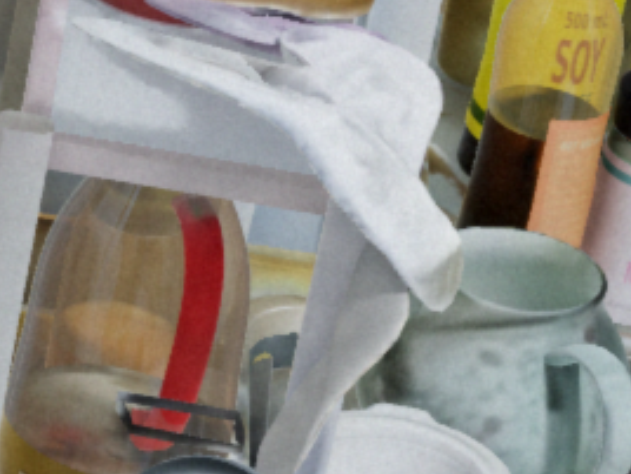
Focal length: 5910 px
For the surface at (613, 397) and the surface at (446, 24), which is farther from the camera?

The surface at (446, 24) is further away.

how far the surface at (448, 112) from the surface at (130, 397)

I'd say 0.72 metres.

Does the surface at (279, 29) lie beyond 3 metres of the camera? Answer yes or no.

No

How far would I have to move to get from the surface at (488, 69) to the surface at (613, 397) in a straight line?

Just about 0.41 metres.

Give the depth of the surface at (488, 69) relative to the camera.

I'd estimate 3.22 metres.

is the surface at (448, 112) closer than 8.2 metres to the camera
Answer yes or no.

Yes

